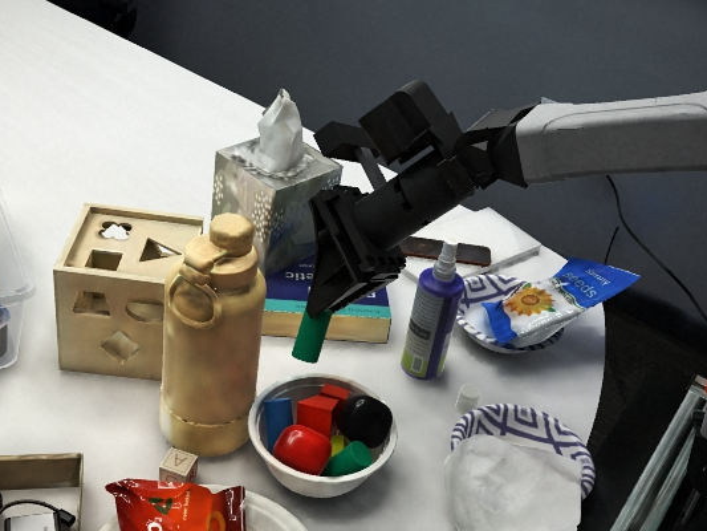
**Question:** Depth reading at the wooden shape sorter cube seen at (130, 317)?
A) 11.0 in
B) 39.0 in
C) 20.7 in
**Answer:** B

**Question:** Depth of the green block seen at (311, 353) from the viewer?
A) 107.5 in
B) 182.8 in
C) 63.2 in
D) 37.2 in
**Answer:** D

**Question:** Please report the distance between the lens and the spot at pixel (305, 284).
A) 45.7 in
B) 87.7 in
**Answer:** A

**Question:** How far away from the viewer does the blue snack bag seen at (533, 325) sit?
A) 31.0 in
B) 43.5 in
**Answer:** B

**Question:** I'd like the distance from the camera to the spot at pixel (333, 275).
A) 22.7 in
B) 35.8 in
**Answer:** B

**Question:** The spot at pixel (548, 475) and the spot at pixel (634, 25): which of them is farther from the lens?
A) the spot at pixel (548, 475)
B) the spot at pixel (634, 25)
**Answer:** B

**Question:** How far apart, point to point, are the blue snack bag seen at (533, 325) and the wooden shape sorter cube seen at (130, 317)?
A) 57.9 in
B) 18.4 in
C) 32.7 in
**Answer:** B

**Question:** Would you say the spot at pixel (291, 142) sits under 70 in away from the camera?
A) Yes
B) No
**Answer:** A

